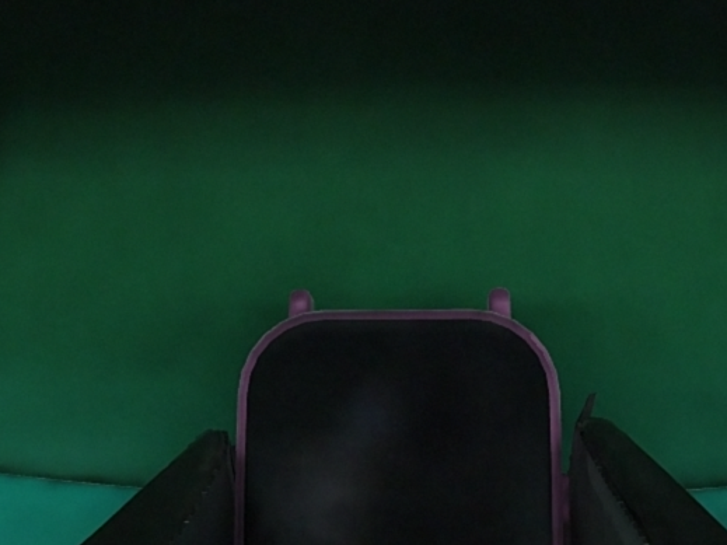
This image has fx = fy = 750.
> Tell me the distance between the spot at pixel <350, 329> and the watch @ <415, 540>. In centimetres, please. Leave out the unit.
2.5
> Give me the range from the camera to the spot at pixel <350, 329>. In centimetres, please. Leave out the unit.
8.5
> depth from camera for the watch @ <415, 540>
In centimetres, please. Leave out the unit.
7.8
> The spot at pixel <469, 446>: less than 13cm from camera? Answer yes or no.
Yes.
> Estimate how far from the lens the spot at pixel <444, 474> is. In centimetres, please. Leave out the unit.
8.0
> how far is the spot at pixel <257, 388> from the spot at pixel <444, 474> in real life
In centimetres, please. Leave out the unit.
2.3
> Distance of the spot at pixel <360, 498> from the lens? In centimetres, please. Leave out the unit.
8.0
